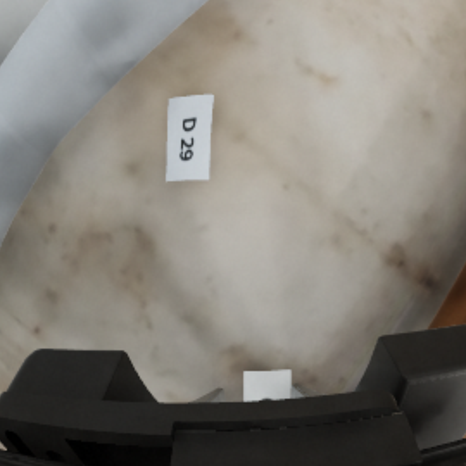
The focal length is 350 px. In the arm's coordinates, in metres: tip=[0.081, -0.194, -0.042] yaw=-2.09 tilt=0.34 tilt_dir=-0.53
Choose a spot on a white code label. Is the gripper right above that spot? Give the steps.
White code label: pixel (192, 130)
Where the gripper would land: (257, 389)
Offset right in the image ≈ -0.021 m
Offset up in the image ≈ 0.120 m
Image right, in the arm's axes = (cos(yaw), sin(yaw)) = (cos(-2.09), sin(-2.09)) = (-0.496, -0.868)
Image up, in the arm's axes = (-sin(yaw), cos(yaw)) = (0.868, -0.496)
Move = offset right * image right + offset up * image up = -0.021 * (-0.496, -0.868) + 0.120 * (0.868, -0.496) = (0.115, -0.041) m
Goal = tip + move = (0.081, -0.194) + (0.115, -0.041) = (0.196, -0.235) m
Length of the move = sqrt(0.115^2 + (-0.041)^2) = 0.122 m
Lined up (within 0.02 m)? 0.122 >= 0.02, so no
